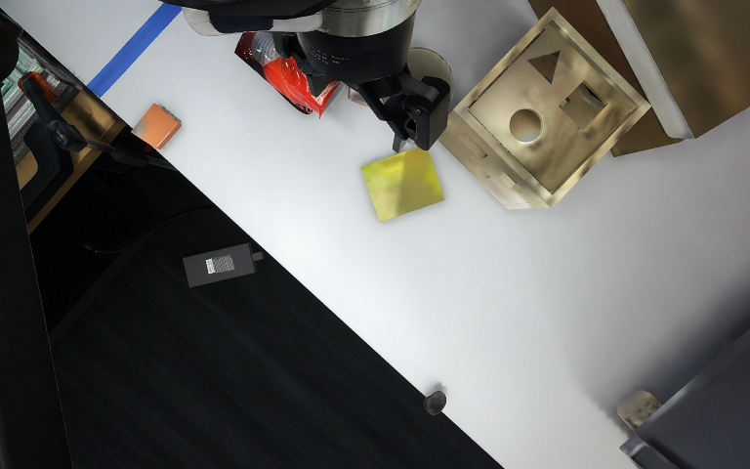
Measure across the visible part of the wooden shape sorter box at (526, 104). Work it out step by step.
Real span ≈ 14.0 cm
Opposite edges: (491, 69), (590, 168)
Apparent span = sqrt((590 - 491)^2 + (168 - 69)^2) = 140 px
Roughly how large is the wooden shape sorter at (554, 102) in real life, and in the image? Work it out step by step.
Real span ≈ 11.9 cm
Opposite edges: (507, 150), (592, 66)
Apparent span = sqrt((592 - 507)^2 + (150 - 66)^2) = 120 px
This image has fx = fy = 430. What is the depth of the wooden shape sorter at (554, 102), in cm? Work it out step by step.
Distance = focal length * real span / apparent span = 430 * 11.9 / 120 = 42.6 cm
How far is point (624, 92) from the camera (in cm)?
42.7
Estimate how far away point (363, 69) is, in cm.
26.1
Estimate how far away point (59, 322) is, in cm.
111.7
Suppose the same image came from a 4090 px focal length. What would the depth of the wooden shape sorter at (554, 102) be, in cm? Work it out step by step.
Distance = focal length * real span / apparent span = 4090 * 11.9 / 120 = 405.6 cm
